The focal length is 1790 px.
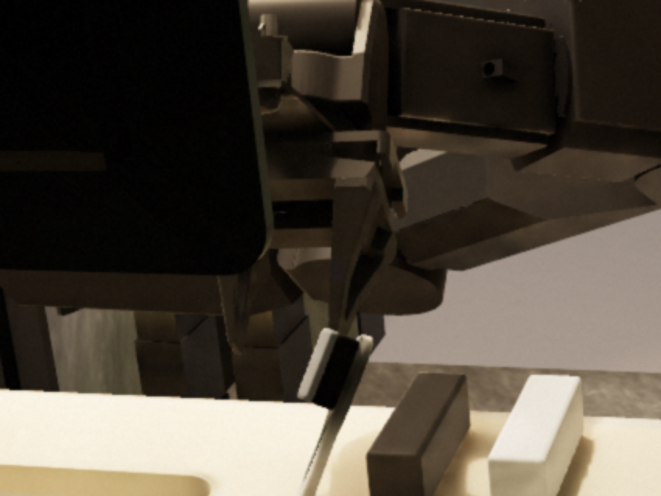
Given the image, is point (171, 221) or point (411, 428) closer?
point (171, 221)

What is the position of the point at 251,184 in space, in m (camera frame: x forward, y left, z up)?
(0.406, 0.018, 0.014)

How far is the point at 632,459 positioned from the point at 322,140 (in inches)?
9.72

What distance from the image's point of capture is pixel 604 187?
1.187 meters

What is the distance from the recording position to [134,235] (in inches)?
16.55

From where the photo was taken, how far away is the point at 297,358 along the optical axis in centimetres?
161.3

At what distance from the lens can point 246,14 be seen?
39.5cm

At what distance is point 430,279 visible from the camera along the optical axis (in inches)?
53.50

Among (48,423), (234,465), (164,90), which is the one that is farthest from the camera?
(48,423)

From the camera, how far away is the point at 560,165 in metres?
1.069

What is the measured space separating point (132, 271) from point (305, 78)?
485 mm

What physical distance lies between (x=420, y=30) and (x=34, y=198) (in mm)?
601

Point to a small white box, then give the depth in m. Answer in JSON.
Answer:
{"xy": [537, 462], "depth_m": 0.892}

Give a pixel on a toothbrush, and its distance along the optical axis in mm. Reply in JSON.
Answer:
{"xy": [339, 377], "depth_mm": 536}

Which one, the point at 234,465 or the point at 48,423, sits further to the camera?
the point at 48,423

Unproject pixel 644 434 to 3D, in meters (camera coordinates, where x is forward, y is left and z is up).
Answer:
(0.983, -0.174, -0.103)

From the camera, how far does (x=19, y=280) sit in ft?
4.859

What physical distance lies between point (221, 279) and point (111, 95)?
0.473 meters

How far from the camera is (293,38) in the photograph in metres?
0.927
